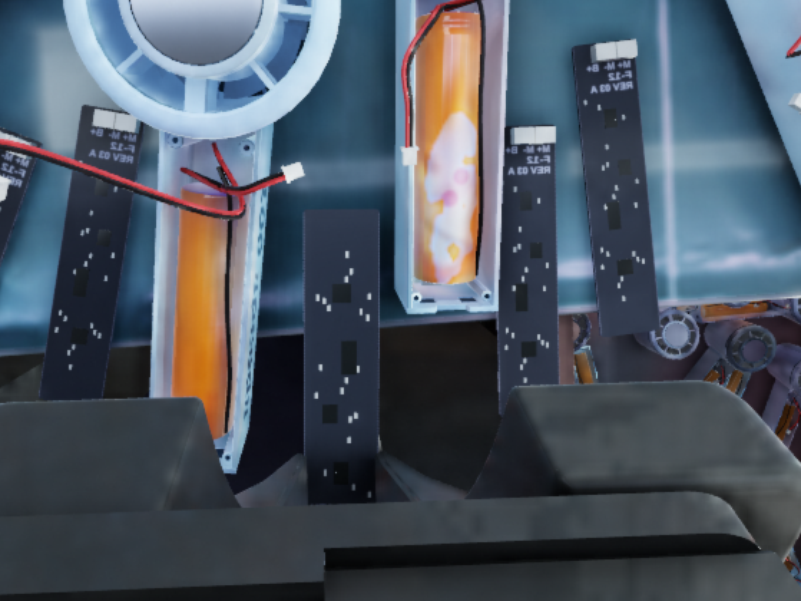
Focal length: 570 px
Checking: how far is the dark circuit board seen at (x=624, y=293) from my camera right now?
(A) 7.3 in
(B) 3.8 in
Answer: (A)
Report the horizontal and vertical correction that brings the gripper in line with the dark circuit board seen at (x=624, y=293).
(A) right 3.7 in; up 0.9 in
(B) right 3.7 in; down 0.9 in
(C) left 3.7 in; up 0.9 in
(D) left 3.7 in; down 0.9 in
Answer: (A)
